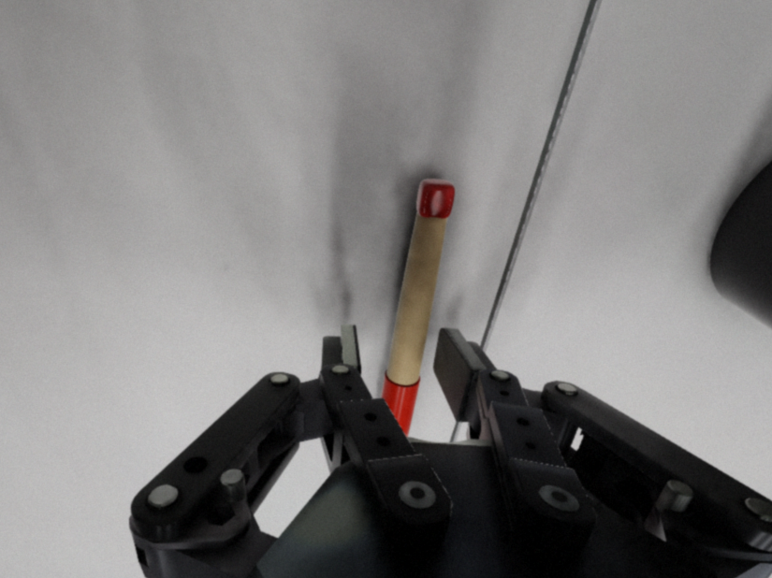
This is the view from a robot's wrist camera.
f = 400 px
If I want the fingers aimed exactly at the spot at (746, 354), how do I shift them without going forward? Round it. Reply in plain English. -> That's 17 cm right and 1 cm down.
In the wrist view, how should the gripper be shifted to sit in line with the spot at (162, 397)? Round it. Reply in plain English. -> 11 cm left and 4 cm down, roughly.
how far forward along the gripper's axis is the spot at (746, 354) relative to the finger tips
Round it. Reply in plain English. -> Around 1 cm to go.
how far do I still have to push forward to be even with the spot at (162, 397)
Round it. Reply in plain English. -> That'd be 2 cm.
